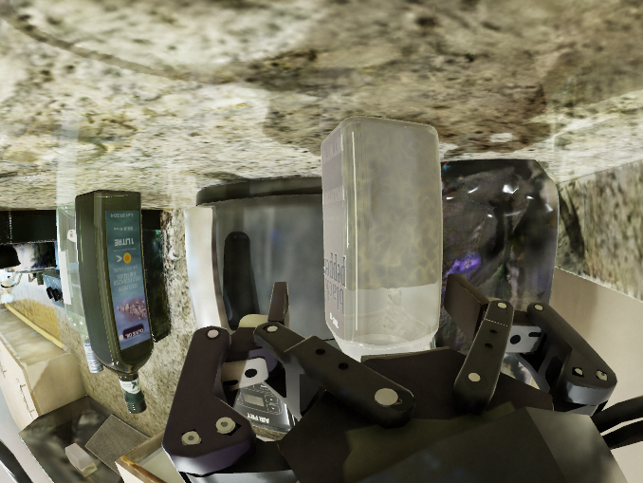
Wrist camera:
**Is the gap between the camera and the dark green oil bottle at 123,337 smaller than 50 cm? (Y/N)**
Y.

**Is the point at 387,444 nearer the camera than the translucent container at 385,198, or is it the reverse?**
The point at 387,444.

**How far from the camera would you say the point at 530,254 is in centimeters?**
21.4 cm.

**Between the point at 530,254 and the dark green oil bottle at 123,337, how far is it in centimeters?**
43.9 cm.

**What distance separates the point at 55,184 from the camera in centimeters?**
20.7 cm.

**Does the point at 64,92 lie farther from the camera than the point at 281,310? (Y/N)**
N.

